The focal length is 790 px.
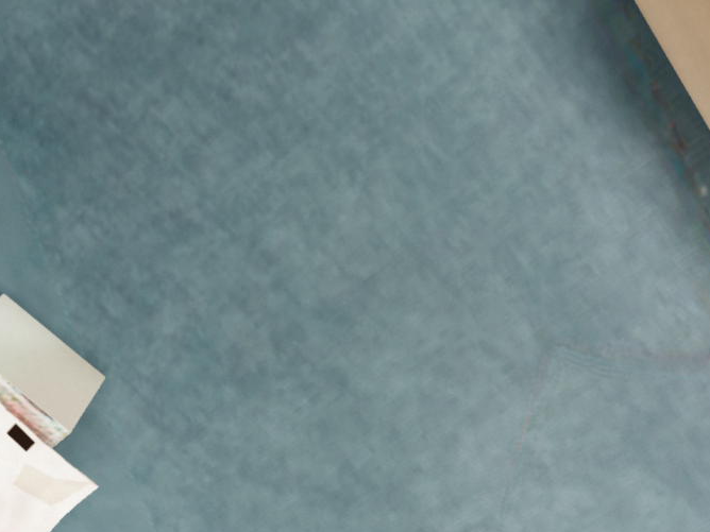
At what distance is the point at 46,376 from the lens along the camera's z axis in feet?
1.148

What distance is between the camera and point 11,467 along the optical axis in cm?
34.3

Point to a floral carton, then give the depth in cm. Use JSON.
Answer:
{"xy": [50, 404], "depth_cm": 34.3}

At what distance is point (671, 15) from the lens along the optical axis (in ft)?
0.751

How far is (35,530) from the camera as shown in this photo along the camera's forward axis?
0.348 m

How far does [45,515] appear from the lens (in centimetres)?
34.7

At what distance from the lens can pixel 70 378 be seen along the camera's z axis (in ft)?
1.181

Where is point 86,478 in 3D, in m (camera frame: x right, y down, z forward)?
(-0.113, 0.090, 0.344)

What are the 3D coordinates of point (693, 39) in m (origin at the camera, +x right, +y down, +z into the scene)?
(0.096, -0.064, 0.217)

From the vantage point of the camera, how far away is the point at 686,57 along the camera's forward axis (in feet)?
0.809

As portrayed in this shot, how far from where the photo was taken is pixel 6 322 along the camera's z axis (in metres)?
0.352
